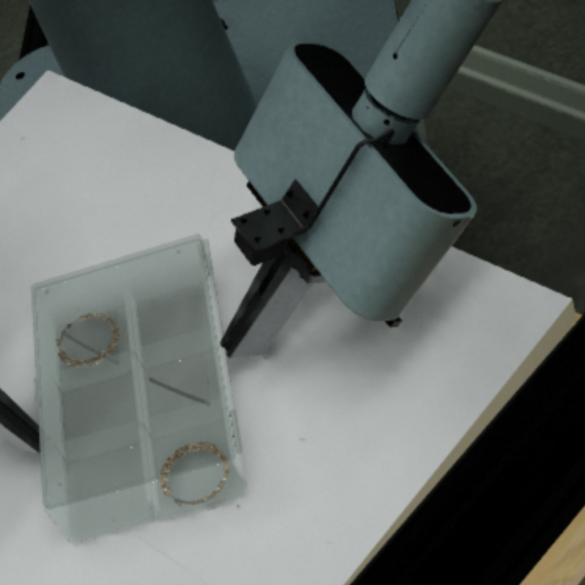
1. What's the actual width of the translucent divided box?
A) 6.4 centimeters B) 12.6 centimeters
B
2. Need depth of the translucent divided box from the camera.
A) 94.2 centimeters B) 390.5 centimeters C) 191.8 centimeters
A
